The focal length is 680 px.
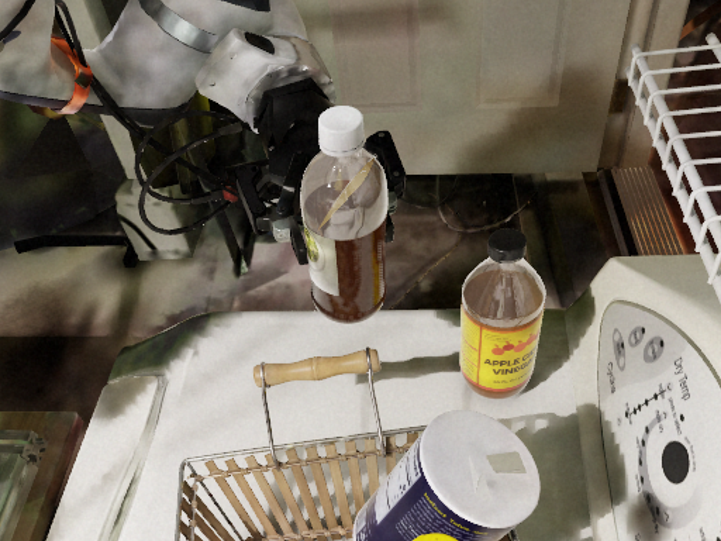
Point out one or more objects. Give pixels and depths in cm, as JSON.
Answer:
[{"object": "white machine", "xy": [104, 474], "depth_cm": 70.1}, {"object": "bottle", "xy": [349, 193], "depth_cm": 47.5}, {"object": "canister", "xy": [475, 476], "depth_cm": 44.1}]

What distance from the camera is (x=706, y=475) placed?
1.596 feet

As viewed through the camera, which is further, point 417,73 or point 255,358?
point 417,73

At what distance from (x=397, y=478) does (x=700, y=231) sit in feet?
0.793

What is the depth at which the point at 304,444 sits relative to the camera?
21.73 inches

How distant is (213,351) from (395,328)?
20.7cm

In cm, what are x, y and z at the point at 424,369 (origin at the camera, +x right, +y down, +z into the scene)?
(6.6, 10.4, 71.4)

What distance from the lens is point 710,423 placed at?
50.1 centimetres

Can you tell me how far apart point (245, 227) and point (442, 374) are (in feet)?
5.482

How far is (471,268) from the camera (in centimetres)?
205.1

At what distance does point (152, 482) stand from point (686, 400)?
1.568ft

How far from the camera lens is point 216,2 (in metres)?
0.598

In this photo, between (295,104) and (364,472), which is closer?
(295,104)

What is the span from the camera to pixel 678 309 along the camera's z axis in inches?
22.60

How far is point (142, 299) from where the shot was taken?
6.911 ft

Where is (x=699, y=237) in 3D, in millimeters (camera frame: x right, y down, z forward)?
(188, -18, 402)

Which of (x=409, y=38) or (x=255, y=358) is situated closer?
(x=255, y=358)

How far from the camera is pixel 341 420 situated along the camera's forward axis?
68.1 cm
